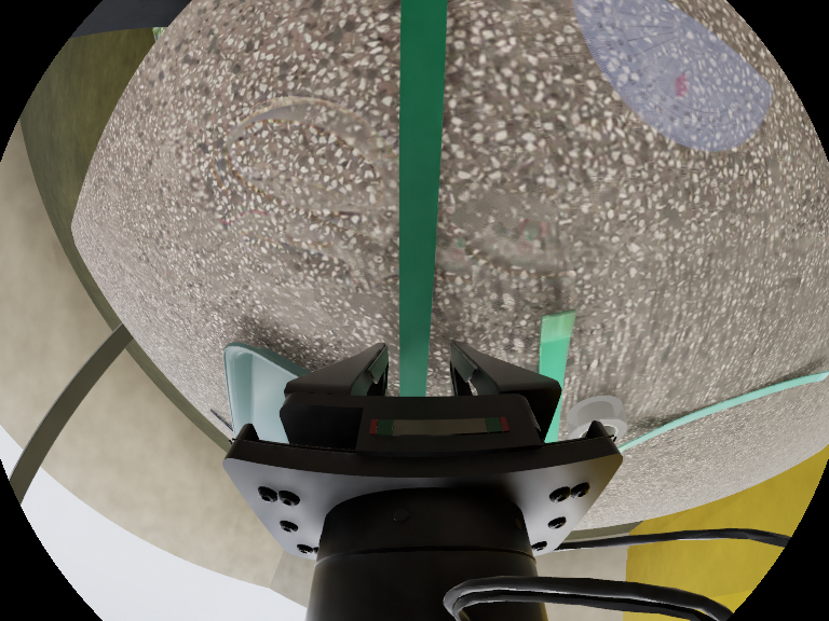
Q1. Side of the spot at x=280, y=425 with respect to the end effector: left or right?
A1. left

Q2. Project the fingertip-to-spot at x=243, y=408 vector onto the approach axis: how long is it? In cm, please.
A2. 6.9

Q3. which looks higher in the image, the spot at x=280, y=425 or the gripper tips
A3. the gripper tips

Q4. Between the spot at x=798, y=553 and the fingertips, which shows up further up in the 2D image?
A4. the fingertips

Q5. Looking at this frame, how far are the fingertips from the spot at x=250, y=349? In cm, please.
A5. 11.1

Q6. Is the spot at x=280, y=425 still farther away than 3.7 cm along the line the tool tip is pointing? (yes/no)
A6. yes

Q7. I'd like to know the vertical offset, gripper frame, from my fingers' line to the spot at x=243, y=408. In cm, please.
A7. down: 11.5

